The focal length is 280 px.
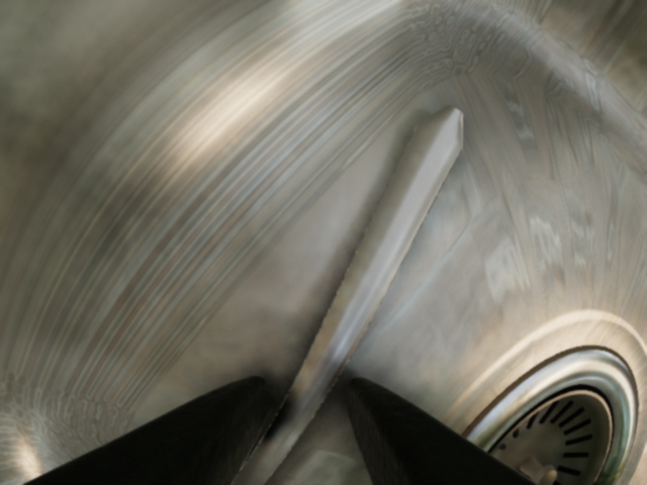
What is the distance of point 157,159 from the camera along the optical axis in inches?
2.66

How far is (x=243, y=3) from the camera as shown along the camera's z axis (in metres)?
0.056

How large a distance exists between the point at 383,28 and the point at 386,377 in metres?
0.120

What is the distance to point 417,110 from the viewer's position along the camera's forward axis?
3.35 inches

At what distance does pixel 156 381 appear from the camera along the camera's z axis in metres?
0.072

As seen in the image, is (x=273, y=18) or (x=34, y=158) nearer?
(x=34, y=158)

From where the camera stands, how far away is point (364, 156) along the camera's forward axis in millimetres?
83

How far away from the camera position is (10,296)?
0.047m

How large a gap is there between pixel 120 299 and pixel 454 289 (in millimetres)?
101

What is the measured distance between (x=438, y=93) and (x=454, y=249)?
56 mm

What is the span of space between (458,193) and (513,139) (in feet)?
0.113

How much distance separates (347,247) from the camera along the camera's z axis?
3.06 inches

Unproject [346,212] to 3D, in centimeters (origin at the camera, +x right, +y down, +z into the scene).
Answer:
(0.6, -0.8, 7.9)

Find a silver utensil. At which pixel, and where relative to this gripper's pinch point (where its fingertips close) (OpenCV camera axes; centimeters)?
(359, 284), offset (1.3, -2.9, 0.4)

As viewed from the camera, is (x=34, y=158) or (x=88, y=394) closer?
(x=34, y=158)

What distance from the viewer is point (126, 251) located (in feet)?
0.232

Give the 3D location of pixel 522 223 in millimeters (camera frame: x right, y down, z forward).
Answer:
(64, -6, 76)

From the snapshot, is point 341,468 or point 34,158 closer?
point 34,158
